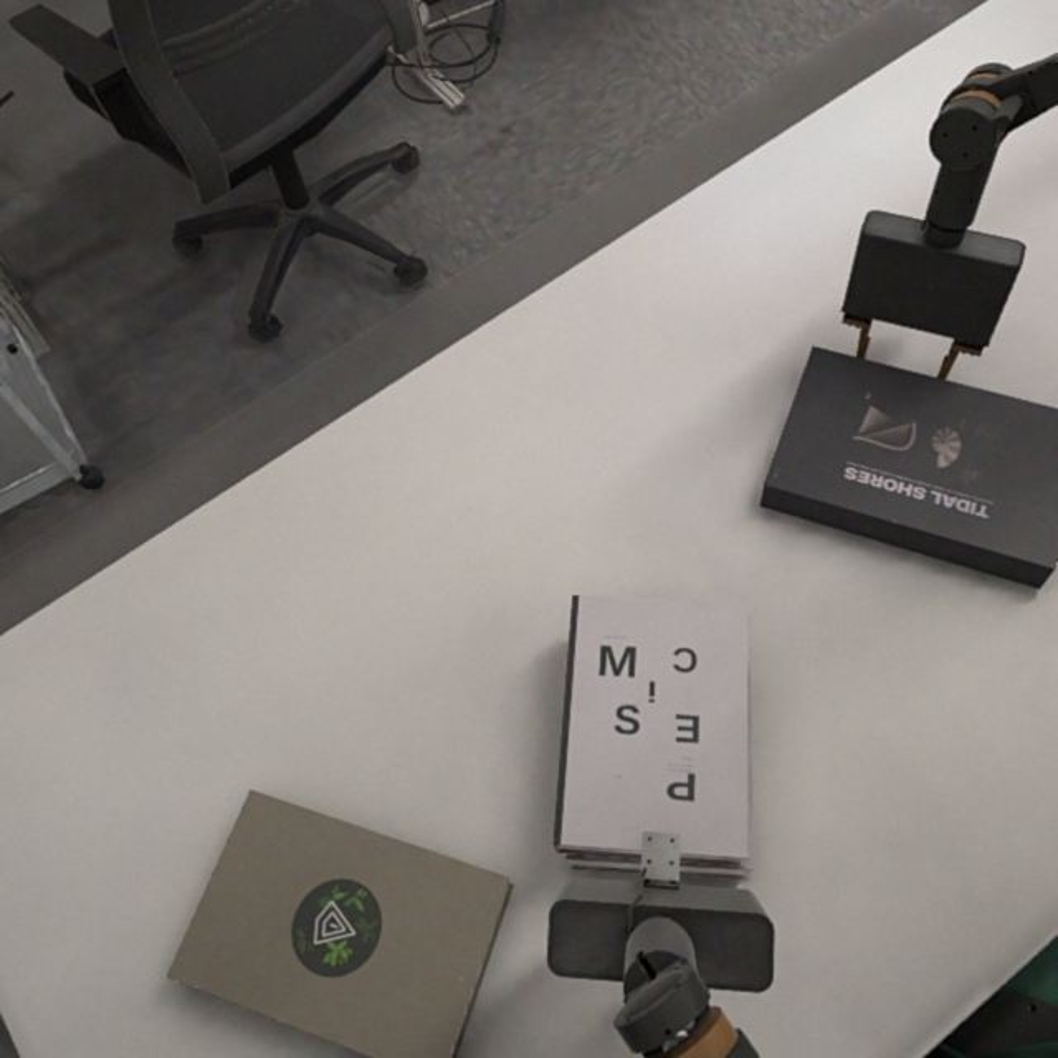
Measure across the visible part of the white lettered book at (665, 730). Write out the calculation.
Physical span ≈ 15.2 cm
Edge pixels: (562, 726), (748, 734)
Apparent span = sqrt((748 - 562)^2 + (734 - 726)^2) = 186 px
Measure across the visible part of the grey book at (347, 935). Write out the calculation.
Physical span ≈ 24.5 cm
Edge pixels: (206, 887), (482, 981)
Apparent span = sqrt((482 - 206)^2 + (981 - 887)^2) = 292 px
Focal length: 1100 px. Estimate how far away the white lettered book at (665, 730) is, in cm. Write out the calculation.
Distance from the camera = focal length * physical span / apparent span = 1100 * 15.2 / 186 = 89.9 cm
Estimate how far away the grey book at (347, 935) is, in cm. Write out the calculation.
Distance from the camera = focal length * physical span / apparent span = 1100 * 24.5 / 292 = 92.3 cm
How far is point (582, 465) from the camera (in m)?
1.121
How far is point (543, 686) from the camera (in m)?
1.015
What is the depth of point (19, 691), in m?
1.062
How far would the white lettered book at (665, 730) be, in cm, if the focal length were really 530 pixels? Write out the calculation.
Distance from the camera = focal length * physical span / apparent span = 530 * 15.2 / 186 = 43.3 cm
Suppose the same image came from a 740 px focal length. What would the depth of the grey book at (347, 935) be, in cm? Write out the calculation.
Distance from the camera = focal length * physical span / apparent span = 740 * 24.5 / 292 = 62.1 cm
